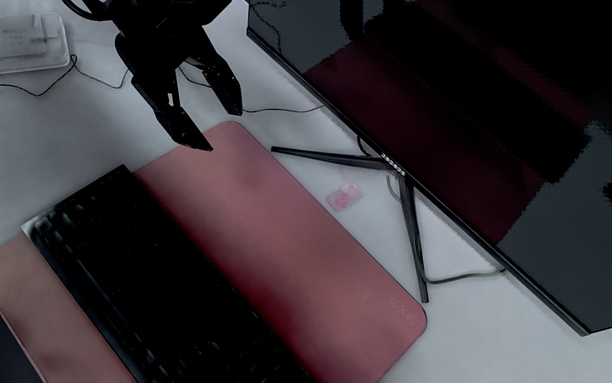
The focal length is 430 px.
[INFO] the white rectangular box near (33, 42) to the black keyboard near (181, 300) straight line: 48.7cm
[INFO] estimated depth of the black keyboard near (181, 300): 53.1cm
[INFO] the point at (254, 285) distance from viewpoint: 57.7cm
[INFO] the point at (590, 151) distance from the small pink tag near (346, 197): 35.2cm
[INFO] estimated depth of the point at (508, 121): 43.0cm
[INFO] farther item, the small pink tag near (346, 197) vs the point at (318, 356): the small pink tag near (346, 197)
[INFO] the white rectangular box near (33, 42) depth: 68.5cm
